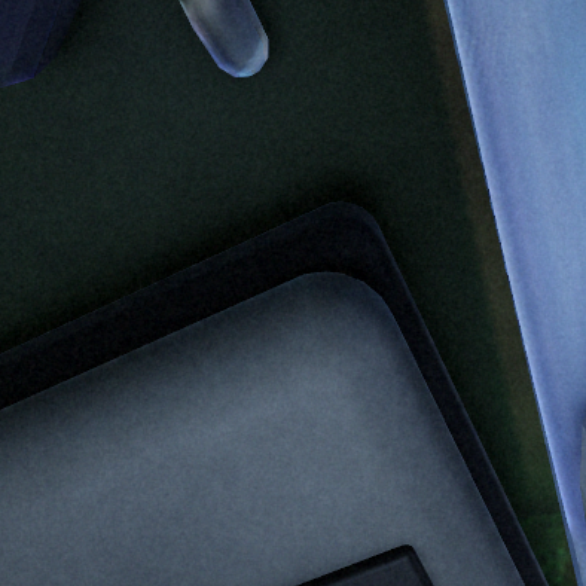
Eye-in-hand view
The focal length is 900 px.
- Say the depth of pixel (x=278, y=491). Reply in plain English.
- The estimated depth of pixel (x=278, y=491) from the camera is 0.453 metres.
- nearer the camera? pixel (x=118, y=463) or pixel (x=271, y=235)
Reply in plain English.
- Between pixel (x=118, y=463) and pixel (x=271, y=235), the one more in the foreground is pixel (x=118, y=463).
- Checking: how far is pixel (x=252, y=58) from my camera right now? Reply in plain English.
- The estimated depth of pixel (x=252, y=58) from the camera is 0.530 metres.
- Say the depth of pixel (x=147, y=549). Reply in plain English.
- The distance from the camera to pixel (x=147, y=549) is 0.468 metres.
